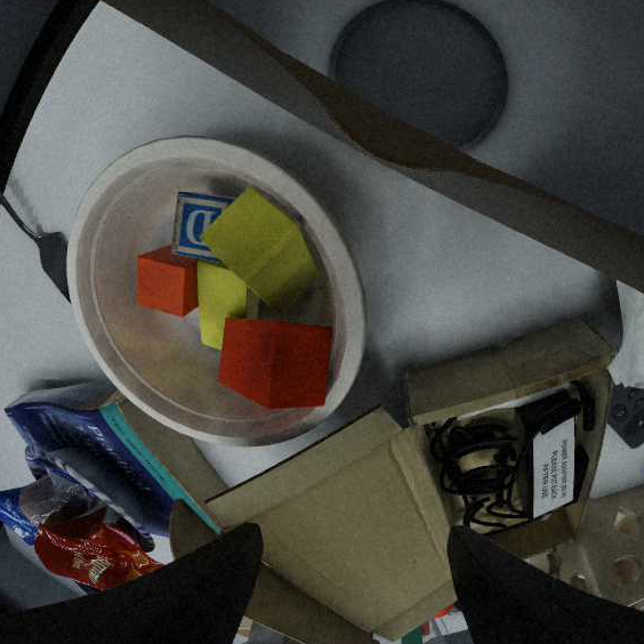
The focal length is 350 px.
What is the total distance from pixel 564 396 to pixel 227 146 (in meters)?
0.248

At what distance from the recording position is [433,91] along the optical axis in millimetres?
129

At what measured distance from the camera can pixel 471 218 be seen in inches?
6.53

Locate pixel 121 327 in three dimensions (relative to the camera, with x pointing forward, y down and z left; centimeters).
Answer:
(17.8, 0.5, 11.6)

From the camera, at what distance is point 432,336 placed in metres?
0.202

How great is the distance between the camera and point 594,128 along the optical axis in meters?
0.054

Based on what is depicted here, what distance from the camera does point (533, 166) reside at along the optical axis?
0.063 m

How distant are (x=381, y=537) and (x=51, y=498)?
29.4 centimetres

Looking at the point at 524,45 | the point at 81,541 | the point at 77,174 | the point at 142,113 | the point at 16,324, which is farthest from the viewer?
the point at 16,324

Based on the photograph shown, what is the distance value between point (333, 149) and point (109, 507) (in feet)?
1.148

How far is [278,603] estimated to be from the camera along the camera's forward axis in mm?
168

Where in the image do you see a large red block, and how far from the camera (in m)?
[283, 347], 0.137 m

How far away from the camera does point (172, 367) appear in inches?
7.80

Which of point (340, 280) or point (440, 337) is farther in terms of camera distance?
point (440, 337)

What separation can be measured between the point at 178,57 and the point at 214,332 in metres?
0.162

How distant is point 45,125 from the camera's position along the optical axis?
168 mm

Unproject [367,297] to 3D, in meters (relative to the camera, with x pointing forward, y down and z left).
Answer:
(0.196, -0.014, -0.026)

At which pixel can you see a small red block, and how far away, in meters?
(172,296), 0.166 meters

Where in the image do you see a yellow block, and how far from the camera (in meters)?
(267, 241), 0.122 meters

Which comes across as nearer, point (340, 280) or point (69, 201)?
point (340, 280)
